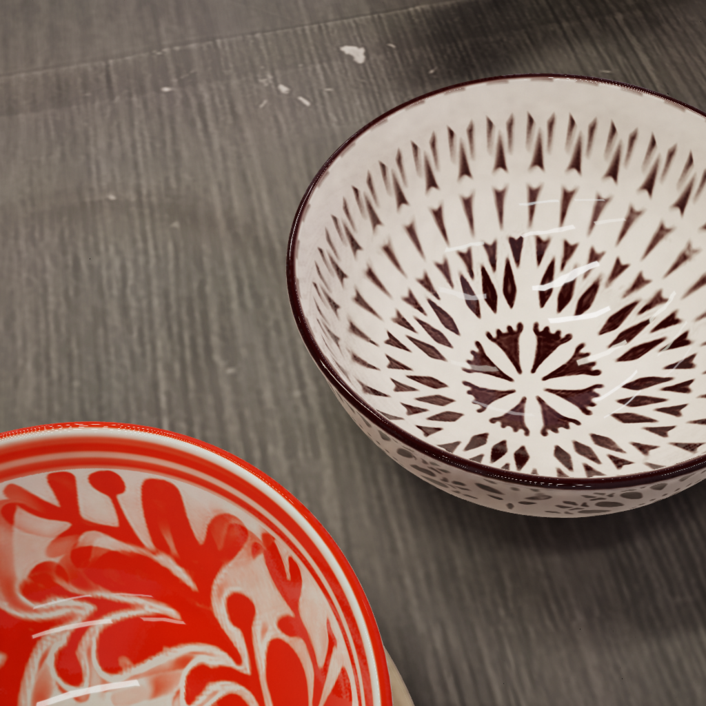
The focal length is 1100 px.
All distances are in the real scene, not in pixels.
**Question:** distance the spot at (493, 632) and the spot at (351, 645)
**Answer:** 7.2 centimeters

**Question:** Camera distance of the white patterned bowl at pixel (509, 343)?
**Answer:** 27.9 centimeters

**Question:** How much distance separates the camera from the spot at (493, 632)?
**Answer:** 24.8 centimeters

